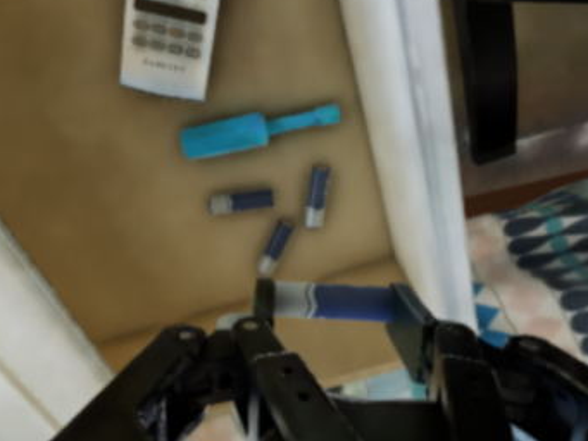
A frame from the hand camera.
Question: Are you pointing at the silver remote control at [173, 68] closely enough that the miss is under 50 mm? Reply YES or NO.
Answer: NO

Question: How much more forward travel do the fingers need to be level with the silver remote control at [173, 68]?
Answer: approximately 4.0 in

